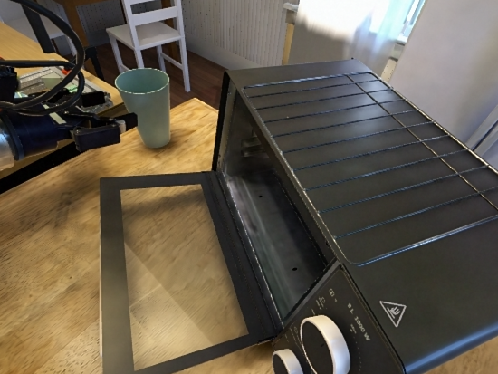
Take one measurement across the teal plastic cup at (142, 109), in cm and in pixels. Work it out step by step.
Actual span ≈ 13.8 cm
Edge pixels: (141, 68), (144, 143)
Span in pixels = √((144 - 141)² + (143 - 68)²) = 75 px
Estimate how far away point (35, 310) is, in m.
0.348
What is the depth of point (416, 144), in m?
0.286
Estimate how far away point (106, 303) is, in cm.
30.0
